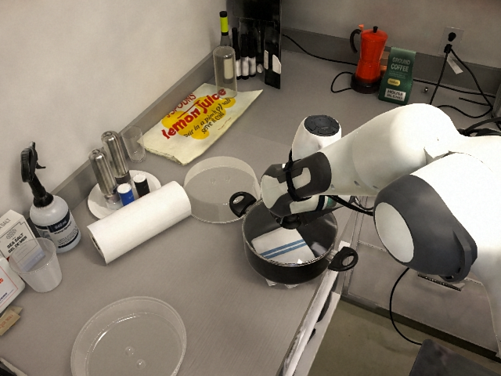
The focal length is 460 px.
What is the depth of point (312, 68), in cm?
197.6
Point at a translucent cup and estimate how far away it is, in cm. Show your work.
Location: (31, 268)
Endpoints: (20, 244), (59, 283)
Size in the image = sqrt((59 - 20)^2 + (283 - 244)^2) = 55 px
Actual size ≈ 14.3 cm
Depth = focal length * actual size / size in the image = 460 * 14.3 / 55 = 119.6 cm
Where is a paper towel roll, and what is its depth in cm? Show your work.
Location: (169, 211)
Endpoints: (95, 246), (186, 193)
Size in the image = sqrt((186 - 95)^2 + (246 - 193)^2) = 105 px
Actual size ≈ 28.6 cm
Depth = focal length * actual size / size in the image = 460 * 28.6 / 105 = 125.3 cm
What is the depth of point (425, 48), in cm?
181.3
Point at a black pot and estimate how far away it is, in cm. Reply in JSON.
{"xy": [300, 272], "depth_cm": 111.8}
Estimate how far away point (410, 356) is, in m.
1.987
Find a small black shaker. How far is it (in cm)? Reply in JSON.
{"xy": [143, 191], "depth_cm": 139.2}
